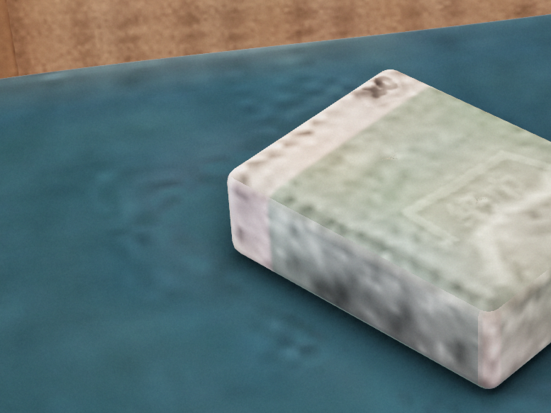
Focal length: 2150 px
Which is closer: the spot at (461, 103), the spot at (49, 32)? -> the spot at (461, 103)
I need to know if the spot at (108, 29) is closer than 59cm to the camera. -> no
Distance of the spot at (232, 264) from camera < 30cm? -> no
